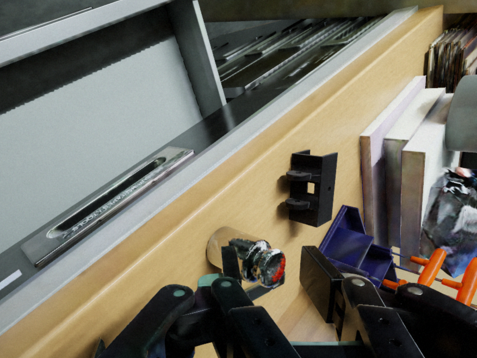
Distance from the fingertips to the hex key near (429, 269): thirty-two centimetres.
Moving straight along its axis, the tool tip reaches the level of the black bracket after fifteen centimetres.
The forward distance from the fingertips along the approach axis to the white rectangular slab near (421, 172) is twenty-six centimetres.
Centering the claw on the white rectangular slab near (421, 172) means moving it twenty-six centimetres right and zero centimetres up.
